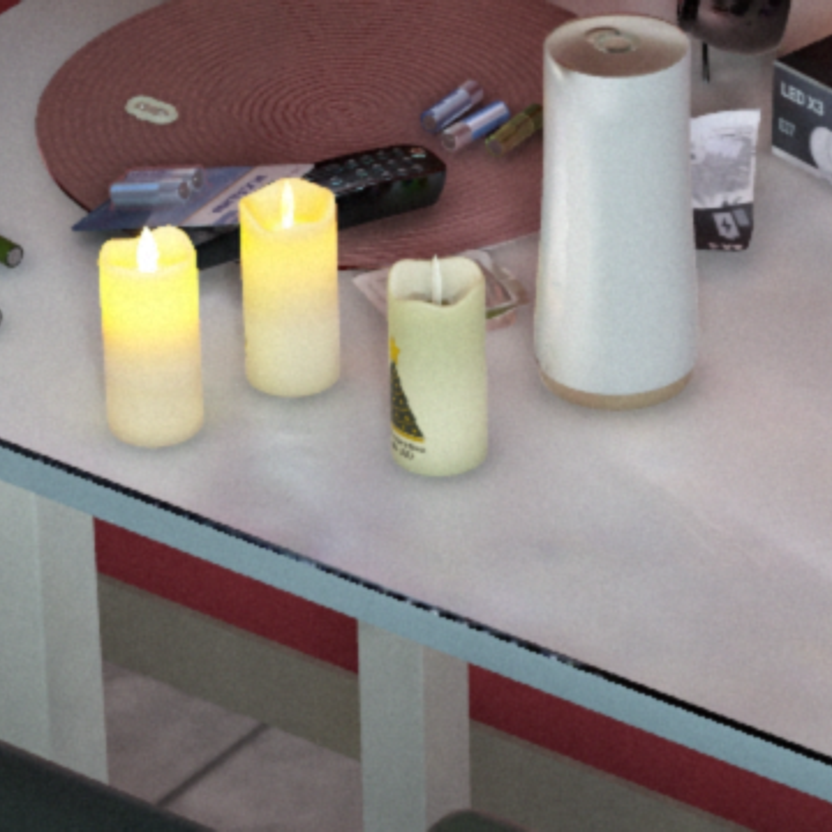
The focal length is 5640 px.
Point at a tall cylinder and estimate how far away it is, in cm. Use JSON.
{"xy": [622, 338], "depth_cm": 306.5}
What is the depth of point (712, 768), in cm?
404.8
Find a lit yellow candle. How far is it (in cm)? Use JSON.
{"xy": [299, 329], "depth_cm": 308.4}
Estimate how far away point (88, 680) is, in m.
3.474
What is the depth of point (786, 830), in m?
4.031
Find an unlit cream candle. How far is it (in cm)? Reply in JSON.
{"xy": [431, 350], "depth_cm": 299.3}
